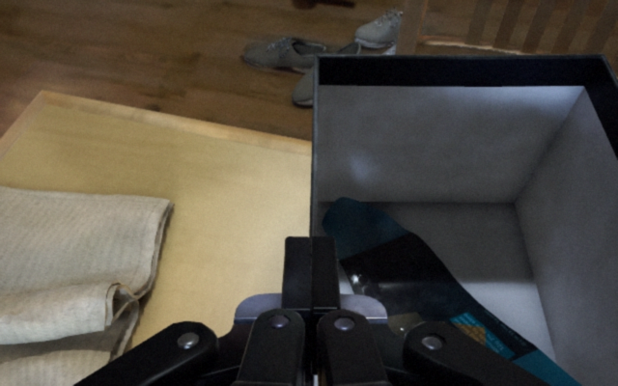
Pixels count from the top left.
Depth reading at the grey shoe seen at (271, 54)? Answer in inches. Just the number.
63.4

How much farther from the viewer is pixel (336, 189) than pixel (475, 363)? Answer in inches. Just the number.
7.1

please estimate depth for pixel (217, 71)
Answer in inches. Just the number.
64.9

Does pixel (176, 289) lie farther from the camera than pixel (594, 74)? Answer yes or no.
yes

Which one is more distant from the lens: pixel (20, 154) or pixel (305, 40)?
pixel (305, 40)

Distance, the grey shoe seen at (271, 54) to pixel (594, 74)? Answer in inches. Just the number.
58.3

Based on this photo, what's the distance between pixel (305, 40) and pixel (475, 363)? Answer in inches. Just the number.
68.7

